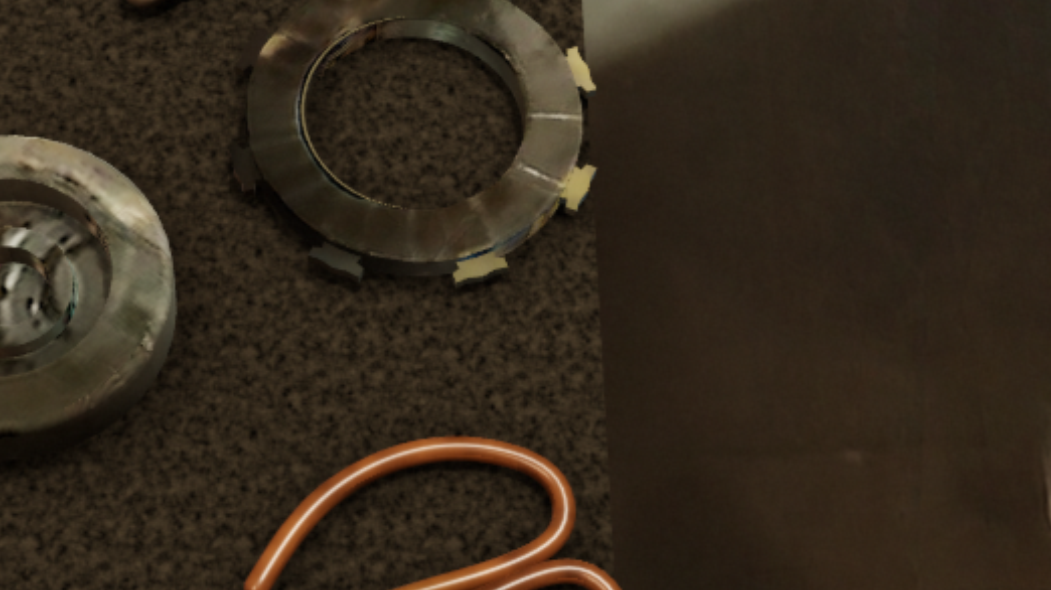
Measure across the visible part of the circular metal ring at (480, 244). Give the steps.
Actual size ≈ 11.1 cm
Opposite edges: (245, 115), (581, 135)
Size in the image = sqrt((581 - 245)^2 + (135 - 115)^2) = 337 px
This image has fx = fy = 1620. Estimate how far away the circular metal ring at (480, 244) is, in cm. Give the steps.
Distance = focal length * actual size / size in the image = 1620 * 11.1 / 337 = 53.4 cm
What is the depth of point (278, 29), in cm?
54.6
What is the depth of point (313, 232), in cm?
52.1
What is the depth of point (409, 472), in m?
0.503
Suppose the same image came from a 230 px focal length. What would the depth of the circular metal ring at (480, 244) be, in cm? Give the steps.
Distance = focal length * actual size / size in the image = 230 * 11.1 / 337 = 7.6 cm
